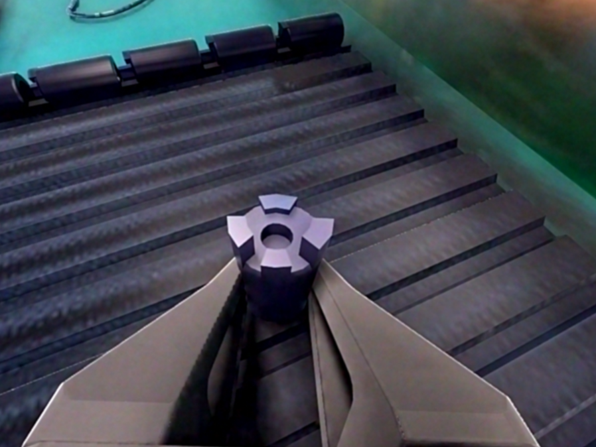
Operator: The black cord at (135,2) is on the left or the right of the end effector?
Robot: left
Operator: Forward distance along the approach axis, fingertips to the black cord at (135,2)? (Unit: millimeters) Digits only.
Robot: 309
